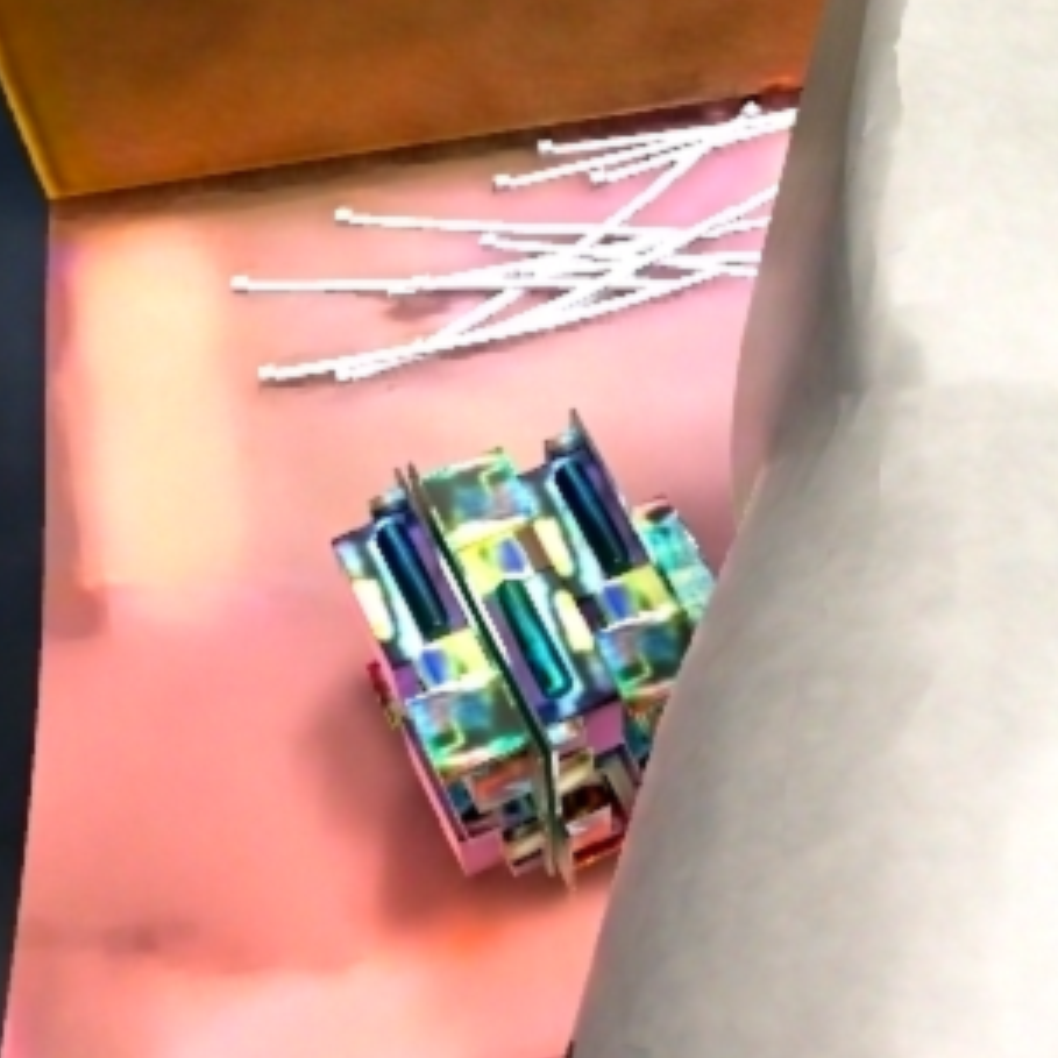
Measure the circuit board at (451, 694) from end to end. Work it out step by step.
True size ~ 8.1 cm
Edges: (368, 524), (505, 803)
Size in the image = sqrt((505 - 368)**2 + (803 - 524)**2) = 311 px
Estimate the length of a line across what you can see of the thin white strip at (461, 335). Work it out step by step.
True size ~ 14.8 cm
Edges: (258, 380), (694, 285)
Size in the image = sqrt((694 - 258)**2 + (380 - 285)**2) = 446 px
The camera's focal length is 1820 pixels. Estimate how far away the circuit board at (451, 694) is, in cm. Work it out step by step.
Depth = focal length * true size / size in the image = 1820 * 8.1 / 311 = 47.4 cm
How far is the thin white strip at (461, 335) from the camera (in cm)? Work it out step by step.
Depth = focal length * true size / size in the image = 1820 * 14.8 / 446 = 60.4 cm
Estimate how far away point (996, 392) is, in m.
0.276
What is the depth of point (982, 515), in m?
0.264
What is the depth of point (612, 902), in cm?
27.0
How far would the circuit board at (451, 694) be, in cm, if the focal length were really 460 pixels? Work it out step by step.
Depth = focal length * true size / size in the image = 460 * 8.1 / 311 = 12.0 cm
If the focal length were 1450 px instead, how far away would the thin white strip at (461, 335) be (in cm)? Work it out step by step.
Depth = focal length * true size / size in the image = 1450 * 14.8 / 446 = 48.1 cm
